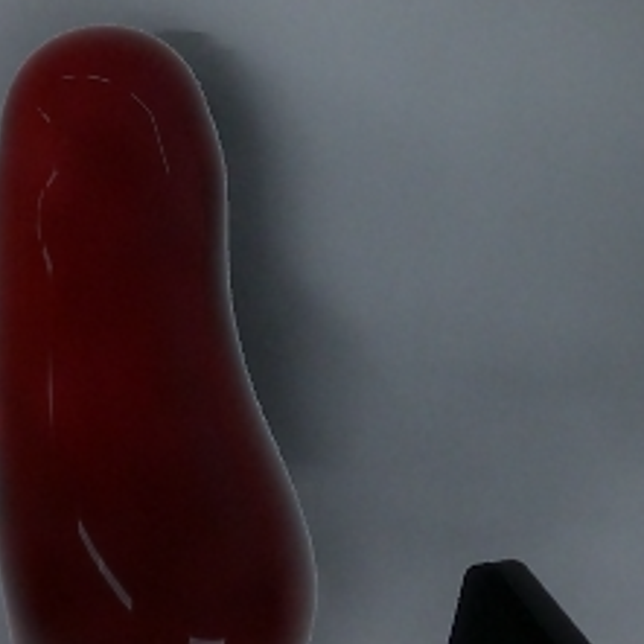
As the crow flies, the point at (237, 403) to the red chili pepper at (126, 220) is 2.4 cm.
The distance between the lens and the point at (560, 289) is 11.2 cm.
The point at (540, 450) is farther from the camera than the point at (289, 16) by 2.8 cm.
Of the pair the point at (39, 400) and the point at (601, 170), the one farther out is the point at (601, 170).
